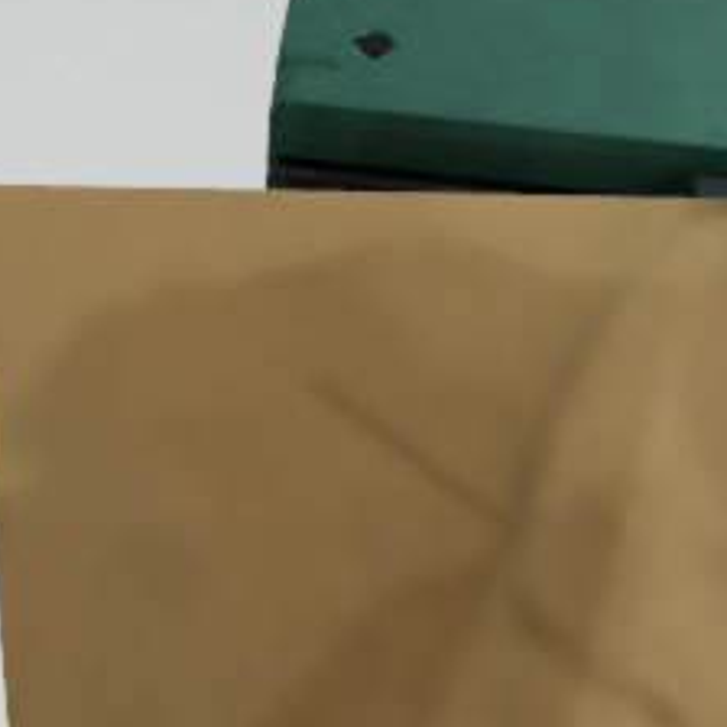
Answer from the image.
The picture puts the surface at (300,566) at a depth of 8 cm.
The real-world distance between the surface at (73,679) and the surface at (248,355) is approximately 2 cm.
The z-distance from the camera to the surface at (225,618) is 8 cm.
